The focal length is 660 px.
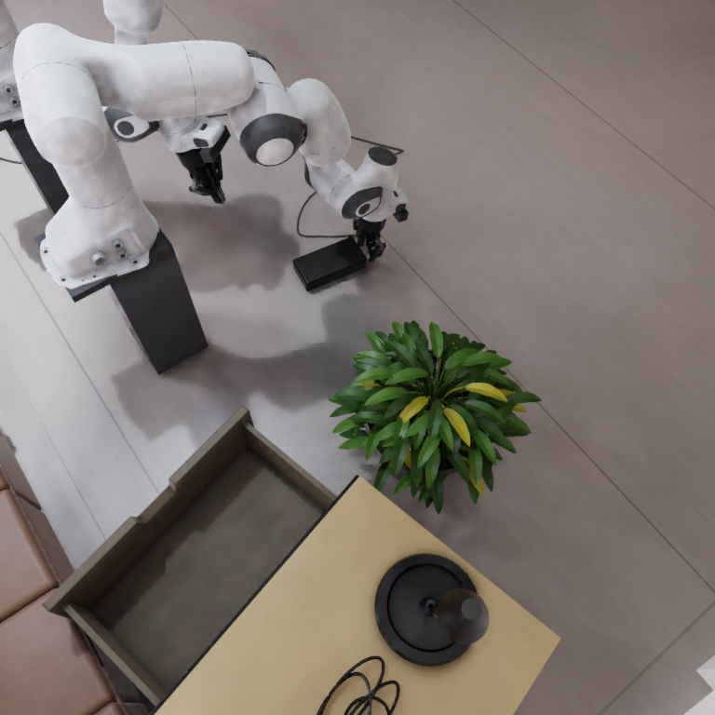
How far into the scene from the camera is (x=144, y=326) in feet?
4.716

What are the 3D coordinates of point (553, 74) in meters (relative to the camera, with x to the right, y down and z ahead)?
(0.645, -0.931, 2.172)

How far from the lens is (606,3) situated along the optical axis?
2.360 metres

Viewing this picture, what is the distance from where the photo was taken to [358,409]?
4.314ft

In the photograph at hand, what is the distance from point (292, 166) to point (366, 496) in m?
1.189

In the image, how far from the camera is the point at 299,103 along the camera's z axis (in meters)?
1.168

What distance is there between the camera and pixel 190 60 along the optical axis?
1.007 meters

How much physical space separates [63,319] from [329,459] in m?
0.778

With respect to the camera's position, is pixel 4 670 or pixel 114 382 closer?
pixel 4 670

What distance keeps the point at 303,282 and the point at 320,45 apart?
98.5 centimetres

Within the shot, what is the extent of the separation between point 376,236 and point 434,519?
712 mm

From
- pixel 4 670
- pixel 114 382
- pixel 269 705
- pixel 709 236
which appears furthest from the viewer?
pixel 709 236

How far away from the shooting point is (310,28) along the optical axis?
7.400 feet

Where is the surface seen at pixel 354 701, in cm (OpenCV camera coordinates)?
(-0.5, 49.3, 94.5)

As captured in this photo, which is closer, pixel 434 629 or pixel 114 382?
pixel 434 629

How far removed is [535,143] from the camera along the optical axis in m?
2.021

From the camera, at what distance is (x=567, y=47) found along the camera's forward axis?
223.8 cm
